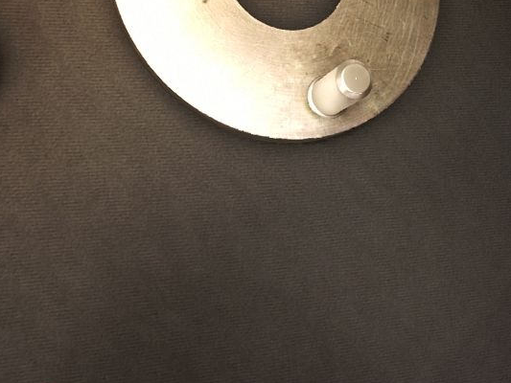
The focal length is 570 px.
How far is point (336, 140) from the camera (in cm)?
23.2
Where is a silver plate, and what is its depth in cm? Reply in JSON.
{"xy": [195, 18], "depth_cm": 21.3}
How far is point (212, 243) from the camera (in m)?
0.215
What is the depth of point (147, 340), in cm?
20.6
